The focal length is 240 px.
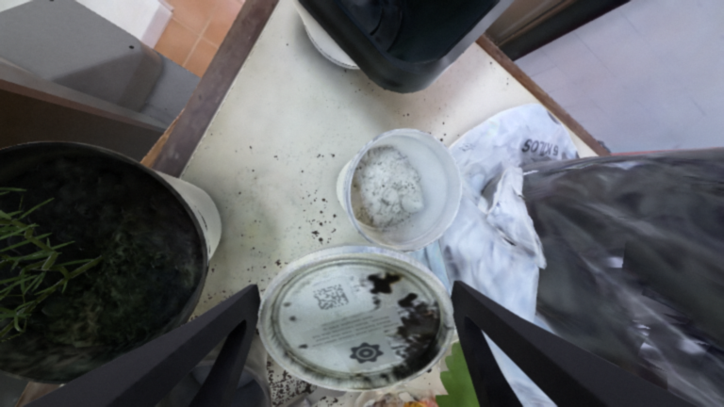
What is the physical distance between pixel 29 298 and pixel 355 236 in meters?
0.24

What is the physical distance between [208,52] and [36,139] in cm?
82.7

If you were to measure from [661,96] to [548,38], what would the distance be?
62.2 centimetres

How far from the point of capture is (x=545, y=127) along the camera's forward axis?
27.5cm

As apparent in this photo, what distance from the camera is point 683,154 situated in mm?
168

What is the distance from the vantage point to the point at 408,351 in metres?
0.13

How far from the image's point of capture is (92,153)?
14.1 cm

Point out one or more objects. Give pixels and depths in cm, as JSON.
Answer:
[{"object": "white plastic tub", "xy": [399, 191], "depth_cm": 23.6}, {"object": "white round lid", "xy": [364, 312], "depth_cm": 11.6}]

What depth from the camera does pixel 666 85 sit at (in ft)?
3.46

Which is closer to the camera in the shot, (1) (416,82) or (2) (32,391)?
(1) (416,82)

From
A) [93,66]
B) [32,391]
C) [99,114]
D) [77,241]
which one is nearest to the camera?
[77,241]

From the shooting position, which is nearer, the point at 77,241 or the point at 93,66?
the point at 77,241

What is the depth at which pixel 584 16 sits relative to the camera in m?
0.88

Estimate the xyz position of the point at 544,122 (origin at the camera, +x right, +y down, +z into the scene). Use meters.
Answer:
(0.206, -0.091, 0.275)

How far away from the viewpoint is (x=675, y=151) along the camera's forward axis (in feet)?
0.58

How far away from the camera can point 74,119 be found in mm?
413

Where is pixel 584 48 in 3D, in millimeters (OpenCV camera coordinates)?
(995, -692, 1086)

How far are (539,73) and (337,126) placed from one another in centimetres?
157.5
